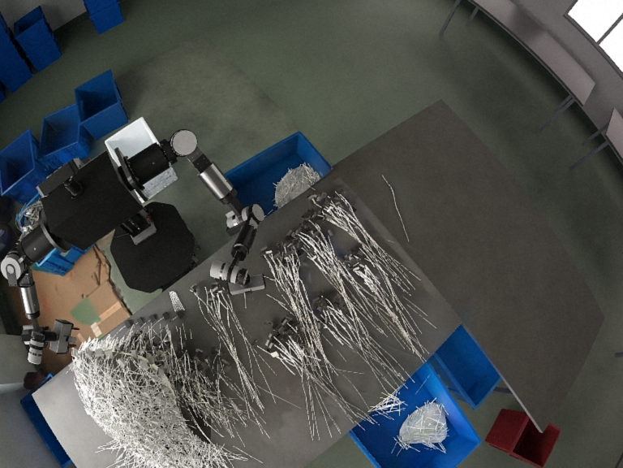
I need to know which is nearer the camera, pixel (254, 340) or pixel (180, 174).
pixel (254, 340)

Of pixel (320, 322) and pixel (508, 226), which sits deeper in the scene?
pixel (508, 226)

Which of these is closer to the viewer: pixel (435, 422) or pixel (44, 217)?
pixel (44, 217)

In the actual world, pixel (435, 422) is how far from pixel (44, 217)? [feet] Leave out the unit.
6.8

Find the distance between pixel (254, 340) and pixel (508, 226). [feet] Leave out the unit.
5.1

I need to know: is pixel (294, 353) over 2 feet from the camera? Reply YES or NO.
YES

